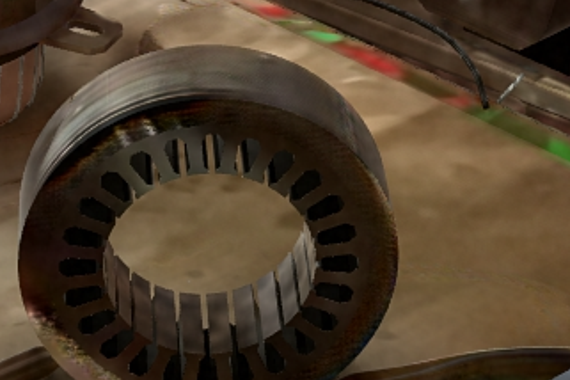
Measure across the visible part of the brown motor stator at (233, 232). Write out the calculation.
Real size ≈ 9.6 cm
Edges: (18, 232), (397, 232)
Size in the image = 397 - 18 = 379 px
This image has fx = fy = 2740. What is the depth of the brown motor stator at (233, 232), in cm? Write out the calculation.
Depth = focal length * real size / size in the image = 2740 * 9.6 / 379 = 69.4 cm
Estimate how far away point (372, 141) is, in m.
0.715
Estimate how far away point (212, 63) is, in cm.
69.3
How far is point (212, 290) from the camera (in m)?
0.779
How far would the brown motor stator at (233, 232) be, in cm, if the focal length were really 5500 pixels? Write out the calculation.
Depth = focal length * real size / size in the image = 5500 * 9.6 / 379 = 139.3 cm
